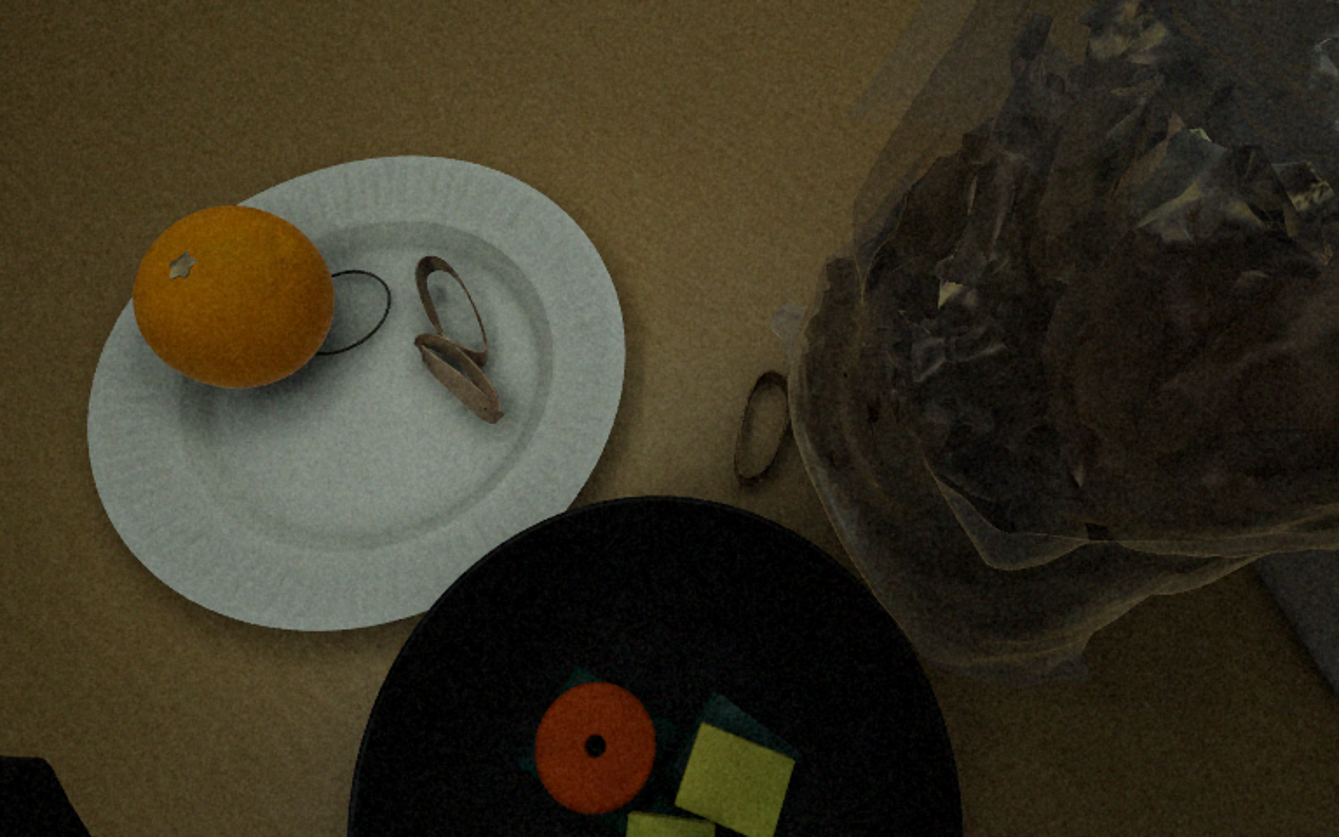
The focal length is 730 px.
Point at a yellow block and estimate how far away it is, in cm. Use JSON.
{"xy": [745, 780], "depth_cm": 22.4}
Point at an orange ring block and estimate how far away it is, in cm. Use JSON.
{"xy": [633, 726], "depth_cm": 23.5}
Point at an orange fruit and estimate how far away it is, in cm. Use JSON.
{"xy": [199, 314], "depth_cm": 27.8}
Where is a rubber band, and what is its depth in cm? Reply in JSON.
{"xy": [469, 391], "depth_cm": 31.7}
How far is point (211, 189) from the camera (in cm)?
37.9
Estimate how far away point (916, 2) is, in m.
0.434
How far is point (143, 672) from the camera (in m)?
0.285
